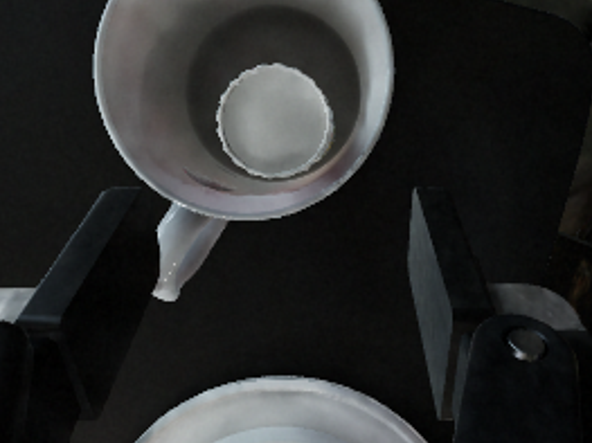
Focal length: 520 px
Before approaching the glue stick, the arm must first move 1 cm to the left and 1 cm up.
